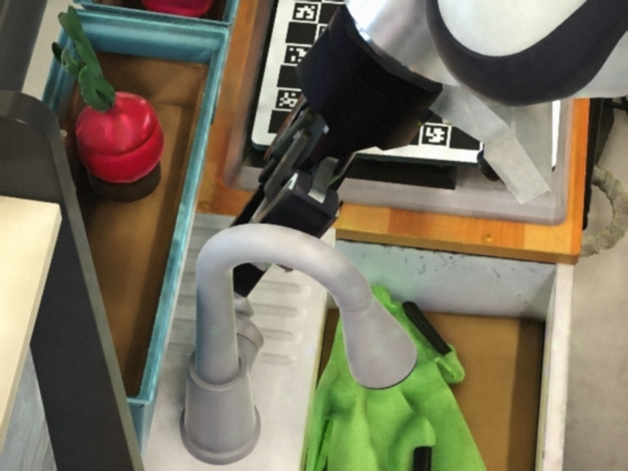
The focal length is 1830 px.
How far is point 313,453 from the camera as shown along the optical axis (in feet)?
3.885

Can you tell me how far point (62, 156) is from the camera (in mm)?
632

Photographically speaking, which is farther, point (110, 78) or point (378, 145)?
point (110, 78)

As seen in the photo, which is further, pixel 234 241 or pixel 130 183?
pixel 130 183

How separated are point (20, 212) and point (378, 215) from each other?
1.963 ft

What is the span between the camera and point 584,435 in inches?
69.73

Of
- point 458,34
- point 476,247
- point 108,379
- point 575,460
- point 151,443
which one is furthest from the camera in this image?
point 575,460

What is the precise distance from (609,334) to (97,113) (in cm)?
91.0

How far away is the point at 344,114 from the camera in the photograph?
97.2 centimetres

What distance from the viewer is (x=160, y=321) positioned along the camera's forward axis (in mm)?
982

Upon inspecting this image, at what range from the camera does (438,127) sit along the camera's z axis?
3.953ft

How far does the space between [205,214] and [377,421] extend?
0.179 metres

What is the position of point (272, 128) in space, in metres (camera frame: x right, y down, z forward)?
(-0.028, -0.071, 1.209)

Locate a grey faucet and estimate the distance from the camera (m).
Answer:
(375,359), 0.977 m

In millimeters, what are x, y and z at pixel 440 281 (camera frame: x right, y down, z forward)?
(86, 31, 1241)

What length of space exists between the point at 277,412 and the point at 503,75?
38.3 cm

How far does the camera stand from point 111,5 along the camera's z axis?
1.150 m

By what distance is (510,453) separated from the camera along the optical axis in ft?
3.950

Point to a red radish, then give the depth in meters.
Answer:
(109, 119), 1.047 meters
